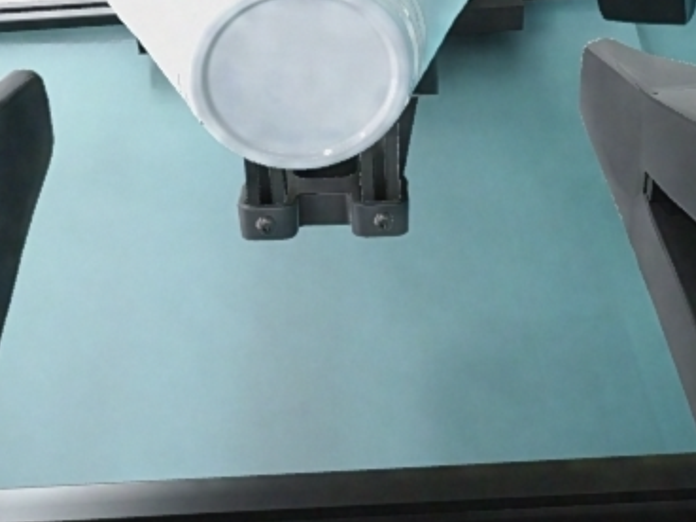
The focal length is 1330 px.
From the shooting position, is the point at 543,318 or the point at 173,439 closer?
the point at 173,439

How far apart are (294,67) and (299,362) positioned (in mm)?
309

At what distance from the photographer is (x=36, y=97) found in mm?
162

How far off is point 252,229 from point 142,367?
0.151 m

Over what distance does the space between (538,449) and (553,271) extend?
91 mm

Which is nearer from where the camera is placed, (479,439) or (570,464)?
(570,464)

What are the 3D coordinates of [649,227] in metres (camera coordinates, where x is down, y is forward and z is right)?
(-0.004, 0.148, 0.034)

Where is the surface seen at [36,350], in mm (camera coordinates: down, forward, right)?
(33, 493, -116)

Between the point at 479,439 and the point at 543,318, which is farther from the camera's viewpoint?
the point at 543,318

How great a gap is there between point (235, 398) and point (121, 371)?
45 mm

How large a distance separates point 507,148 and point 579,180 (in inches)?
1.47

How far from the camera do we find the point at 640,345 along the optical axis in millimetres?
481

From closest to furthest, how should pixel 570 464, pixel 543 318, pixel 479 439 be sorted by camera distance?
pixel 570 464 < pixel 479 439 < pixel 543 318

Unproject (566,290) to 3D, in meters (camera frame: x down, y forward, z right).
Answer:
(0.011, 0.505, 0.083)

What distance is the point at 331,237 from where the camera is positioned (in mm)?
536

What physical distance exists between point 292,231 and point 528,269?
0.610 feet

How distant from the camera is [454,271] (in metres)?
0.516

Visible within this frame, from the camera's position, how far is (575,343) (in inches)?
19.02

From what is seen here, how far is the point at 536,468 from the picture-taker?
0.306 ft

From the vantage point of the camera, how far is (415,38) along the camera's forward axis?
18.1 centimetres

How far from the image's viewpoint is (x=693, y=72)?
14.6cm

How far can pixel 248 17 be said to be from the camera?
0.572 ft

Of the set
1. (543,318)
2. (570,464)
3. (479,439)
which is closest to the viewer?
(570,464)
